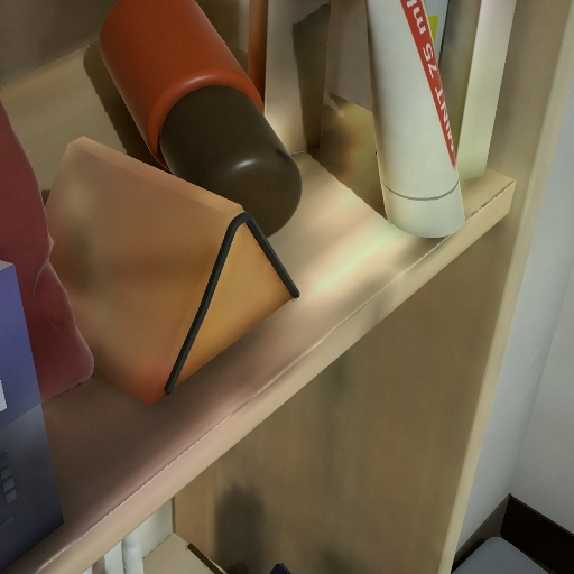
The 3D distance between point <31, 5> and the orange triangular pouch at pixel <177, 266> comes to 23.4 centimeters.
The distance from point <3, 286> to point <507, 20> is 26.8 centimeters.
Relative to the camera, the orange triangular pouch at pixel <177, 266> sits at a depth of 38.6 centimeters.
